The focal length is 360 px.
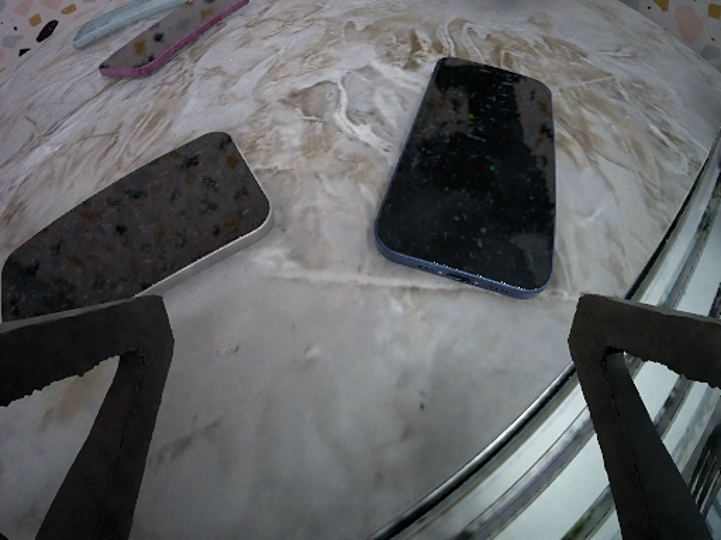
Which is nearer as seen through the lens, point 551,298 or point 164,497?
point 164,497

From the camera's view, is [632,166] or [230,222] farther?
[632,166]

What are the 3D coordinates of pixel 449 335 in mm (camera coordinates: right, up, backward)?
(31, -23, -122)

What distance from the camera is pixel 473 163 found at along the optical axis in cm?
14.9

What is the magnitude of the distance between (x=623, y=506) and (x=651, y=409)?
0.088 metres

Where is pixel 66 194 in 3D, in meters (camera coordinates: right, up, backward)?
(-0.170, 0.044, -0.159)

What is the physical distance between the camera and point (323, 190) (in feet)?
0.501

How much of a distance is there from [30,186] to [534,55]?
370mm

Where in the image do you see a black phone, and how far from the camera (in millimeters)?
(489,179), 144 millimeters

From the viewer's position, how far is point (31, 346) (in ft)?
0.110

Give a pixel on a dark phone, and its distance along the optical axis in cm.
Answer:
[149,58], 20.7 cm

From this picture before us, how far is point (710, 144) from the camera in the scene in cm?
18.7

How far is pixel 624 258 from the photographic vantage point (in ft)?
0.447

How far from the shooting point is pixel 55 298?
11.8 cm

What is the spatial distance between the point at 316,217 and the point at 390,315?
51 mm

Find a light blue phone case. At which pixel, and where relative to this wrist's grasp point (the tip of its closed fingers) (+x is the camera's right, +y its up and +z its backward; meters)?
(137, 14), offset (-0.245, 0.287, -0.197)

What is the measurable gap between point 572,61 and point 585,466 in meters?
0.280

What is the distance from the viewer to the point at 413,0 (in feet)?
0.859

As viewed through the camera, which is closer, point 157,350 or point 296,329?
point 157,350

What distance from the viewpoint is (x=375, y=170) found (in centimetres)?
15.8
